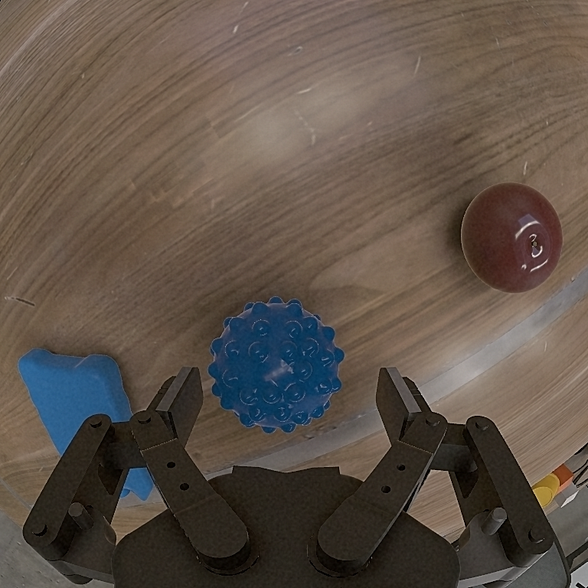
Q1. Depth to the blue spiky ball at (252,354), please. Tell me briefly.
A1. Looks like 10.9 cm.

Q2. Depth to the dark red sphere at (521,249), please. Tell me briefly.
A2. Looks like 10.1 cm.

Q3. Depth to point (280,323), please. Tell me briefly.
A3. Looks like 11.7 cm.

Q4. Depth to point (263,106), please. Tell me briefly.
A4. Looks like 12.7 cm.

Q5. Depth to point (425,178), please. Tell me briefly.
A5. Looks like 13.8 cm.

